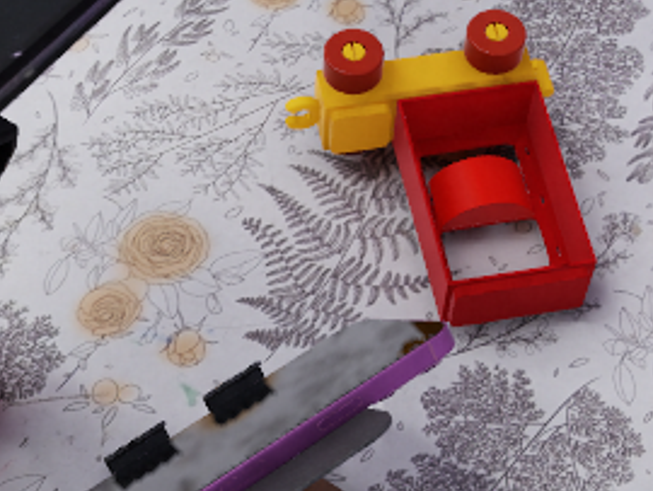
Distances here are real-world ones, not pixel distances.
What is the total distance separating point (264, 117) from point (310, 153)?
3.2cm

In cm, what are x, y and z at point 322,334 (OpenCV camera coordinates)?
(-0.2, 3.8, 67.9)

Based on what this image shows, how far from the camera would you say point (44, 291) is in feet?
2.28

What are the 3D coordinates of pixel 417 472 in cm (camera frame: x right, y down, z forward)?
(3.6, 9.0, 63.5)

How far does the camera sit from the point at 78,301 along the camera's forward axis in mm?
690

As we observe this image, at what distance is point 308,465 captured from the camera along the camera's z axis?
50.3 cm

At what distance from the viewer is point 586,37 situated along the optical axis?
79.7 centimetres

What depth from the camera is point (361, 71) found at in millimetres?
695

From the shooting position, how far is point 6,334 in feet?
2.23

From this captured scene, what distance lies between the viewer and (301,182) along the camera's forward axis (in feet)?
2.41

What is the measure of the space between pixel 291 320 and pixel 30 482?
130 millimetres

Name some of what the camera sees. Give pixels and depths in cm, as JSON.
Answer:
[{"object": "red half round block", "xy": [480, 180], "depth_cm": 70.1}]

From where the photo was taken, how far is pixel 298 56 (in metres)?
0.79
